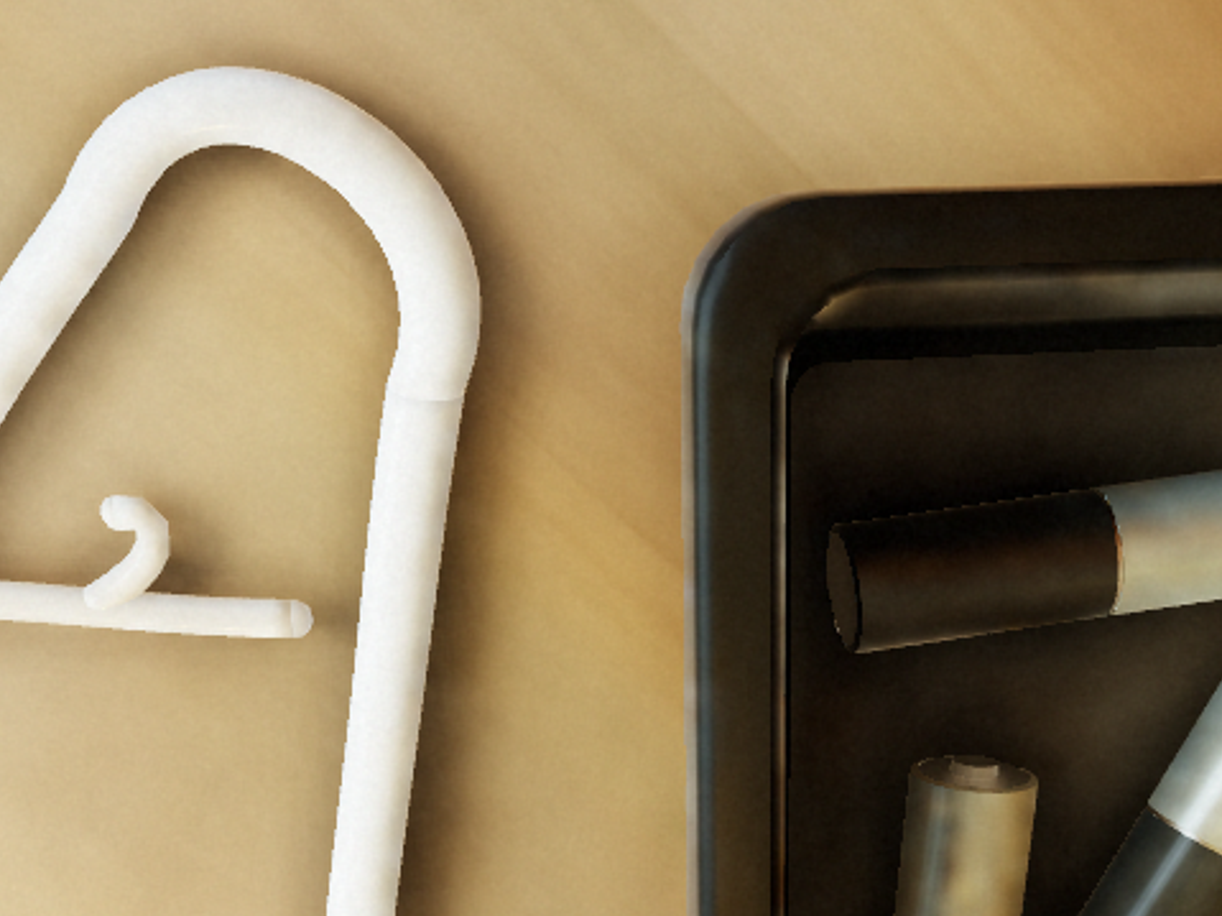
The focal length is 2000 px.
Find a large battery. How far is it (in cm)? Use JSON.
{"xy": [1202, 562], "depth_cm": 21.7}
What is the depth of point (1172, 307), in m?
0.211
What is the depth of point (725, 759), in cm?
18.0
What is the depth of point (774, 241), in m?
0.168
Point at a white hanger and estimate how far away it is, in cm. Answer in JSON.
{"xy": [8, 320], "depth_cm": 20.1}
